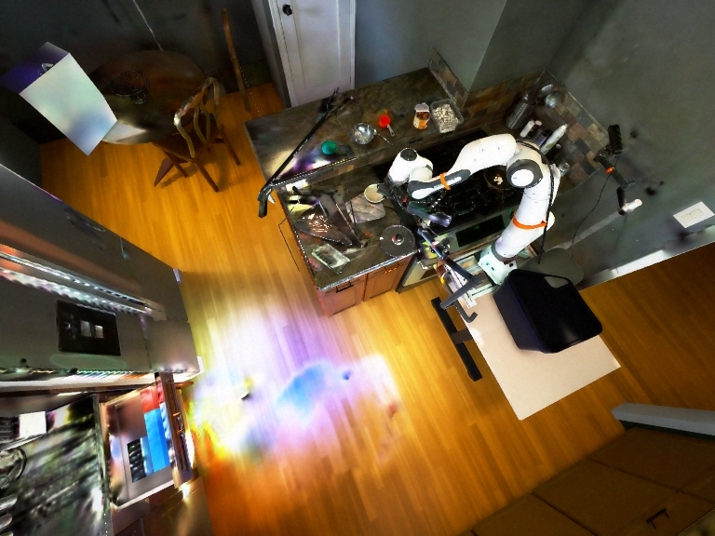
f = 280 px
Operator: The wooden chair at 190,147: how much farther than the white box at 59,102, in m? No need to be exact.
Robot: The front-to-back separation from the white box at 59,102 back to the wooden chair at 190,147 is 0.5 m.
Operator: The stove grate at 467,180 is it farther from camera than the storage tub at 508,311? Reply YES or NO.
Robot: YES
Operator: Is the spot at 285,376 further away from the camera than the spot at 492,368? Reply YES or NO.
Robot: YES
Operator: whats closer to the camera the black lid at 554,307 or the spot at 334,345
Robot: Depth-wise, of the black lid at 554,307 and the spot at 334,345, the nearer is the black lid at 554,307.
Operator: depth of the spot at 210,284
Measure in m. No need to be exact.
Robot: The camera is separated from the spot at 210,284 by 2.4 m.
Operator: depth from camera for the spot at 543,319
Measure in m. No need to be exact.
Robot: The spot at 543,319 lies at roughly 1.3 m from the camera.
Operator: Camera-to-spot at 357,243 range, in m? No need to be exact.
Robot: The spot at 357,243 lies at roughly 1.5 m from the camera.
